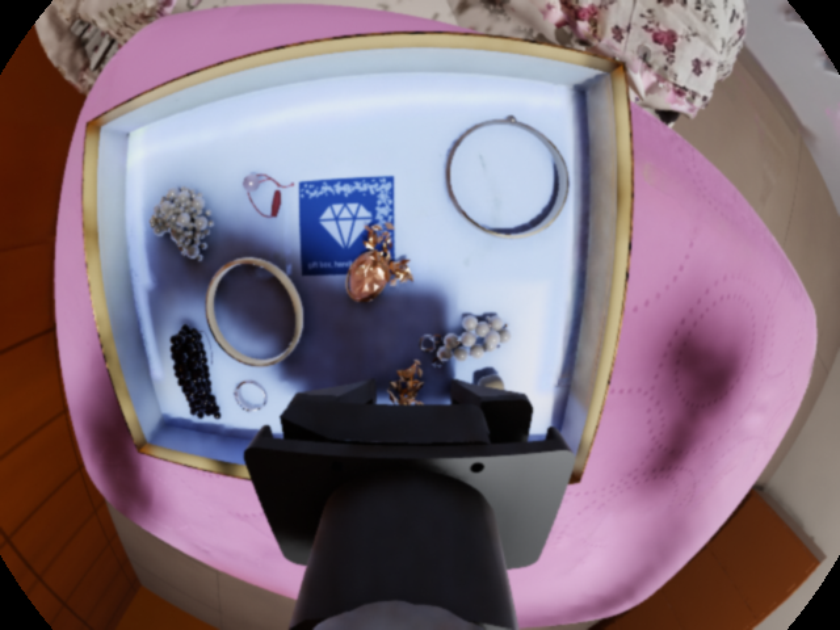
What move in the gripper's own frame would carry the fingertips to point (x=183, y=24)? Answer in a sentence. Measured from the fingertips in the gripper frame, point (x=183, y=24) lies 6.8 inches to the left, 10.4 inches up and 0.5 inches forward.
Q: lateral offset of point (x=714, y=201) from the end effector's fingertips. Answer in a sentence. Taken left-right from the claw, point (x=714, y=201) is located 8.5 inches to the right.
L/R offset to point (x=671, y=143) from the tips? Answer in a sentence. Taken left-right from the claw, point (x=671, y=143) is located 6.9 inches to the right.
